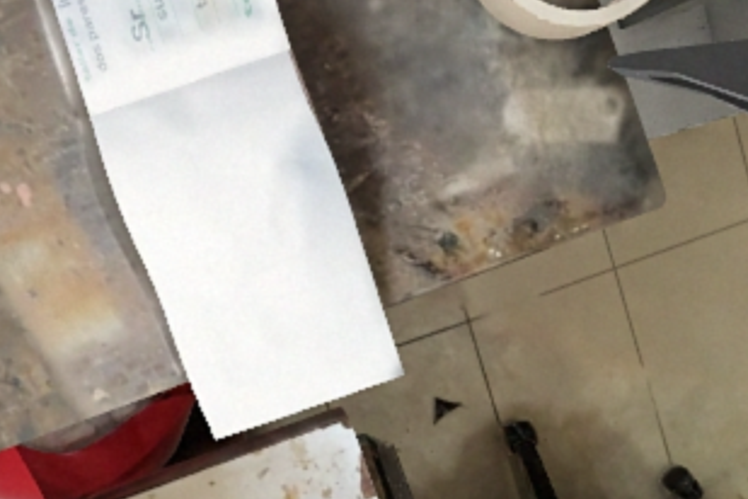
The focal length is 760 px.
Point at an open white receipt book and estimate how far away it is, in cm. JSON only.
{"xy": [228, 202], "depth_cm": 34.4}
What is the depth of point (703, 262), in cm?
156.1
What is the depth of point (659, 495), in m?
1.613
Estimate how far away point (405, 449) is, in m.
1.558
